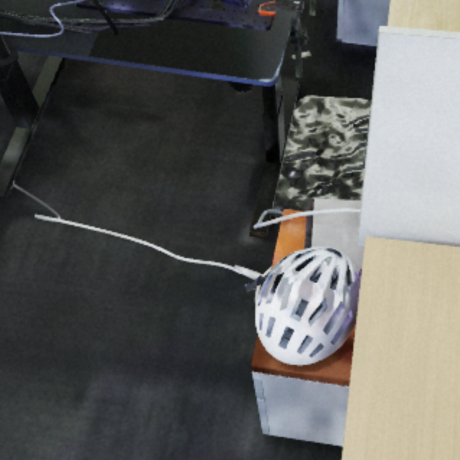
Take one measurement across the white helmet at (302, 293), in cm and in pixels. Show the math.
Physical span: about 21.9 cm
Opposite edges: (284, 257), (331, 353)
Span in the image = sqrt((331 - 284)^2 + (353 - 257)^2) = 107 px
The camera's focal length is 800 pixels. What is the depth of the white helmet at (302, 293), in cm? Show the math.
Distance = focal length * physical span / span in the image = 800 * 21.9 / 107 = 163.7 cm
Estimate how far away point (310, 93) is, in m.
2.722
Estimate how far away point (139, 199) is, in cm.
248.1
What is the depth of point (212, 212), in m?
2.465
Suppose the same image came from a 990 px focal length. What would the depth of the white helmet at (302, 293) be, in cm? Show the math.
Distance = focal length * physical span / span in the image = 990 * 21.9 / 107 = 202.6 cm
